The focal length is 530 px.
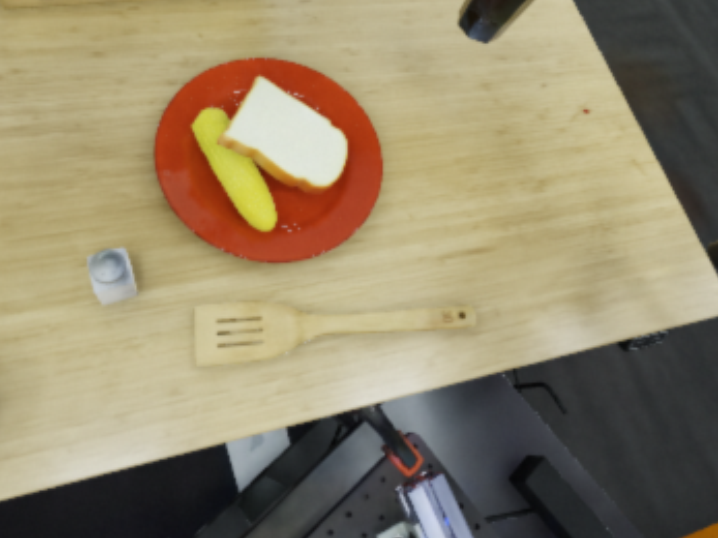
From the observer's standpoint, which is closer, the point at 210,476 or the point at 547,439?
the point at 547,439

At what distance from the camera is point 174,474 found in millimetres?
1226

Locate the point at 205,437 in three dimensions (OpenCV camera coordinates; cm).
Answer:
(-14.4, 15.1, 50.2)

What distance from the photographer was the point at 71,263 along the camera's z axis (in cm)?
50.3

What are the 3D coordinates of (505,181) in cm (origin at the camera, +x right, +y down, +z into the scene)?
(18.1, -11.6, 68.2)

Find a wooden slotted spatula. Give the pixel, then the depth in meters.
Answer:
(278,319), 0.542 meters

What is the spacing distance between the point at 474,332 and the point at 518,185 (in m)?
0.204

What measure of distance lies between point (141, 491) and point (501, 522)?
85.9 cm

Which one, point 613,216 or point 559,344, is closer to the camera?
point 559,344

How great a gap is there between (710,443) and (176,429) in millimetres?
1631

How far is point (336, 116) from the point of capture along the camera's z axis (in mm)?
619

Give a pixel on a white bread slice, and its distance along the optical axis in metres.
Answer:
[265,131], 0.546 metres

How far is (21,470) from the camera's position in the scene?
45.1 cm

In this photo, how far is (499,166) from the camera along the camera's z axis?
0.686m

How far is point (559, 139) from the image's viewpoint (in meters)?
0.727

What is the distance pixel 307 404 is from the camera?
537mm

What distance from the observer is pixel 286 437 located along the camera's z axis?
1.318 metres

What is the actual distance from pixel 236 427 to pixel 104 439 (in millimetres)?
118

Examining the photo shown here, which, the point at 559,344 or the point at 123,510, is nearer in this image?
the point at 559,344
